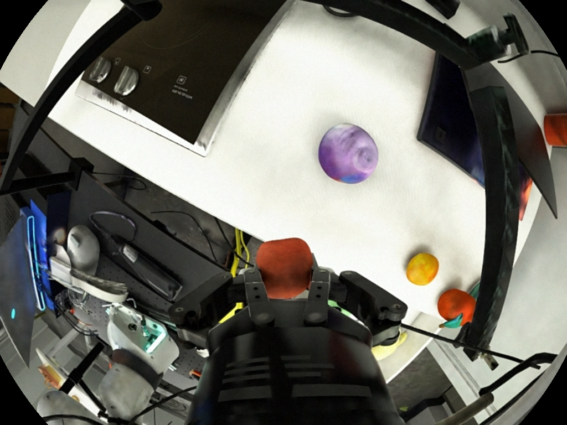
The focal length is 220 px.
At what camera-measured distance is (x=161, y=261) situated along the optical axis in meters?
0.44

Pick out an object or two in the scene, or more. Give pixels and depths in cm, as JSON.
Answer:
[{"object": "hob knob", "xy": [100, 74], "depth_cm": 21.1}, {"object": "purple plush fruit", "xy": [345, 155], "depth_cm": 19.7}, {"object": "orange-red toy", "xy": [292, 274], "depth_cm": 15.2}]

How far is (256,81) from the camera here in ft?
0.78

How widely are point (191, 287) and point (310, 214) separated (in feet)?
1.15

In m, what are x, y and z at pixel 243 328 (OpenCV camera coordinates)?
(-0.020, 0.057, 0.095)

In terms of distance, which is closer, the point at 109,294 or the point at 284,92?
the point at 284,92

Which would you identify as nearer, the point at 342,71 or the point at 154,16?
the point at 154,16

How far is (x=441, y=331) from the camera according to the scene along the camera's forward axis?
49.0 centimetres

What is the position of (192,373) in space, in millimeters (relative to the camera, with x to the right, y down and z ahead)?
(-278, 493, 499)

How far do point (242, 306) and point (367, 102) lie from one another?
0.43 metres

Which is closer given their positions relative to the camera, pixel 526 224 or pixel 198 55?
pixel 198 55

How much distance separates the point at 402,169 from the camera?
262 millimetres

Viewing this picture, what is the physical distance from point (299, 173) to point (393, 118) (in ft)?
0.49

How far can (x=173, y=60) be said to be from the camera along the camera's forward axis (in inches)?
8.74

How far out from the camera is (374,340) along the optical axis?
9.6 cm

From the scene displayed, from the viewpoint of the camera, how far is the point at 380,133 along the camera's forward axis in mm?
252

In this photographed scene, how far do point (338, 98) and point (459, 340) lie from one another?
337 mm

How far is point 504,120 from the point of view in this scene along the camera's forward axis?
0.287ft
